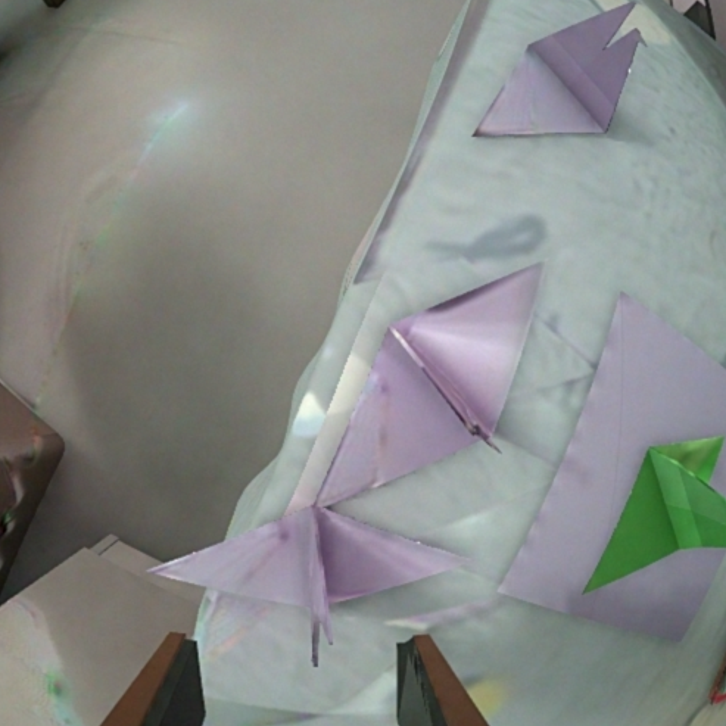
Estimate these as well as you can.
- the lilac paper square at (675, 407) offset above or below gripper aim (wrist camera): 5.9cm up
- estimated depth of the lilac paper square at (675, 407): 17.6cm
- required lateral move for the lilac paper square at (675, 407): Right
- fingertip plane to the spot at (688, 358): 8.2cm
- which closer to hand, the spot at (642, 165) or the spot at (305, 595): The spot at (305, 595)
